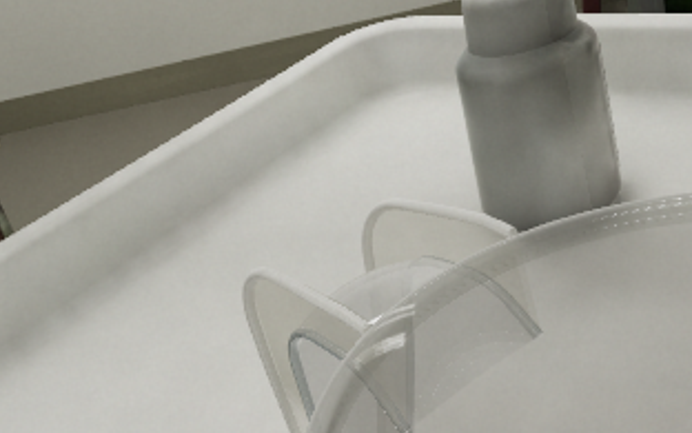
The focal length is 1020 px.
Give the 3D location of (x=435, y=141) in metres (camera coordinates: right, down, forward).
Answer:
(0.034, -0.028, 0.381)

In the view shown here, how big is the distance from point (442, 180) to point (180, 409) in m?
0.128

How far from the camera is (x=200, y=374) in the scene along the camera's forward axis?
0.281 meters

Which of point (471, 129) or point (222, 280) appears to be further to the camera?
point (222, 280)

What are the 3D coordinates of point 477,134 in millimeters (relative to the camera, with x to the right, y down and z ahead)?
(38, -24, 295)

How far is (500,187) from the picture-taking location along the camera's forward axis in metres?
0.298

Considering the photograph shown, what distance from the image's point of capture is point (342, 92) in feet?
1.386

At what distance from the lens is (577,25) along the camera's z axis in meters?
0.287

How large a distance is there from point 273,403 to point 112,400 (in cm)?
5.0

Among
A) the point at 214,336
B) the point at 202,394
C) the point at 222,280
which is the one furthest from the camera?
the point at 222,280

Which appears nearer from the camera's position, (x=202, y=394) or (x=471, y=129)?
(x=202, y=394)

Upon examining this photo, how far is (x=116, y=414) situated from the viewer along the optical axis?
27.4cm

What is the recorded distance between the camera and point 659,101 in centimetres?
35.9

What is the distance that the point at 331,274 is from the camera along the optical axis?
0.312 metres

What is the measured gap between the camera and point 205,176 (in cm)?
37.3

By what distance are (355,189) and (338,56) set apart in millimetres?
86
